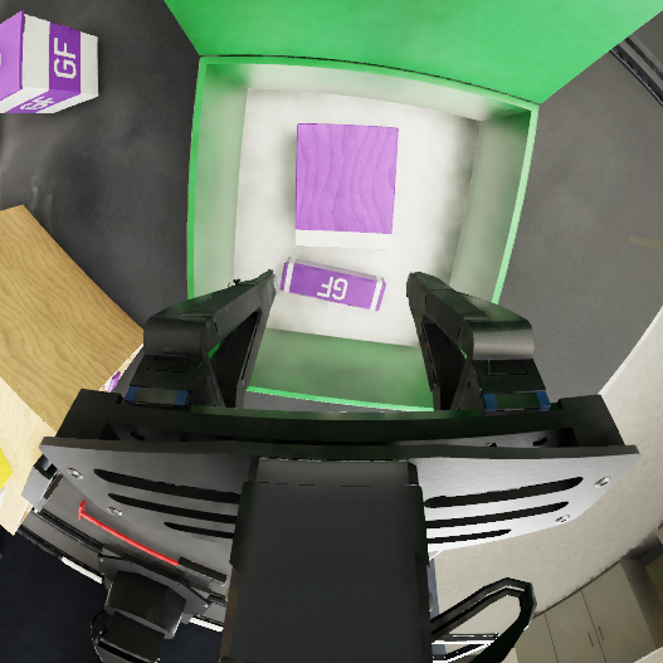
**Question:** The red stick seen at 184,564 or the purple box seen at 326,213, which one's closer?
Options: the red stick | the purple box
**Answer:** the purple box

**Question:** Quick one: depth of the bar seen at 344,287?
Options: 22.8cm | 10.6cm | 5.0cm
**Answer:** 22.8cm

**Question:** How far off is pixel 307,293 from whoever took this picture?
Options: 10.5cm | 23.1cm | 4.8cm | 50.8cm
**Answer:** 23.1cm

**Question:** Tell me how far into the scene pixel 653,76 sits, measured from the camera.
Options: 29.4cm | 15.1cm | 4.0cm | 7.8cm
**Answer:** 15.1cm

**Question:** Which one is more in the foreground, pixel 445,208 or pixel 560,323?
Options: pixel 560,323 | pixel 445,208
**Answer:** pixel 445,208

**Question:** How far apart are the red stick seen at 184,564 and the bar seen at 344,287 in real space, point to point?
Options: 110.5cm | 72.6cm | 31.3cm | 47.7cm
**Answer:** 47.7cm

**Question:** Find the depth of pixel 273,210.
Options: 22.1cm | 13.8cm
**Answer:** 22.1cm

